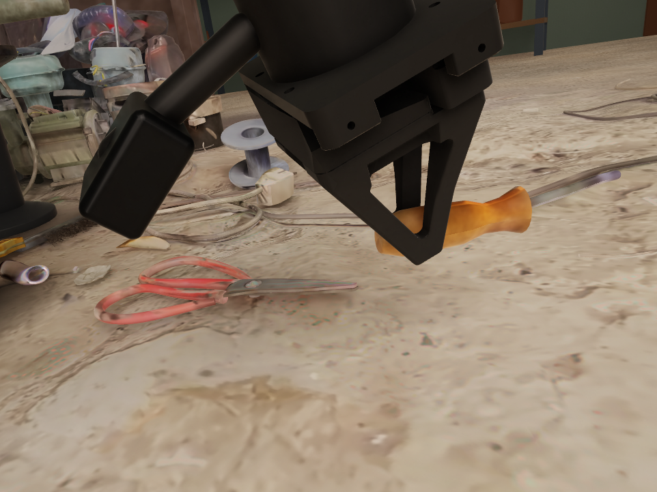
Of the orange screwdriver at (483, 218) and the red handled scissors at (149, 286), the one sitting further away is the red handled scissors.
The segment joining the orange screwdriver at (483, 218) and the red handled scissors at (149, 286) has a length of 10.1 inches.
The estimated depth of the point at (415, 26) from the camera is 6.5 inches.
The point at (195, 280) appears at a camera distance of 14.8 inches.
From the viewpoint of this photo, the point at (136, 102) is 6.5 inches away.
